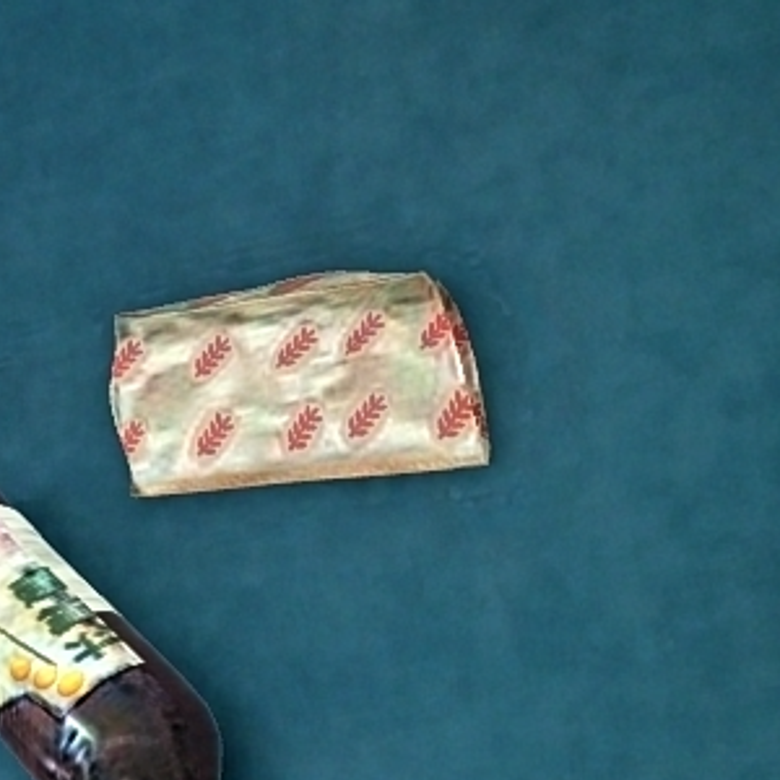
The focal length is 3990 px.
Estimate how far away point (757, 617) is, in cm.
143.8
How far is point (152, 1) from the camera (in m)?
1.601
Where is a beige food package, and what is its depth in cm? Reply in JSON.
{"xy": [391, 349], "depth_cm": 150.5}
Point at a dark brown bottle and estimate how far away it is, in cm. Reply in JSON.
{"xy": [53, 659], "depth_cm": 149.6}
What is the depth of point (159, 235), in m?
1.581
